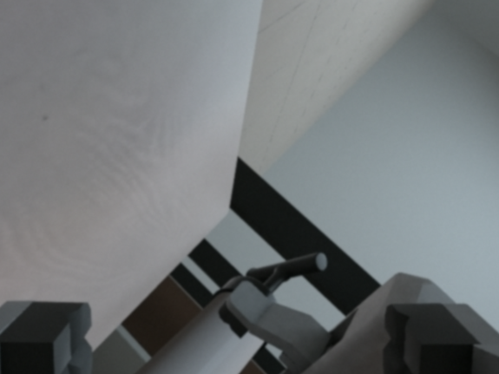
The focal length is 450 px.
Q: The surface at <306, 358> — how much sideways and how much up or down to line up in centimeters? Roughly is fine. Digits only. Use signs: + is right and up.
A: (3, -7)
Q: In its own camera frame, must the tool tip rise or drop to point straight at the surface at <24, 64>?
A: up
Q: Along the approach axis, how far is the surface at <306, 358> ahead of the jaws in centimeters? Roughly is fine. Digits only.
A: 10
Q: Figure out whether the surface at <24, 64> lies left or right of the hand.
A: left
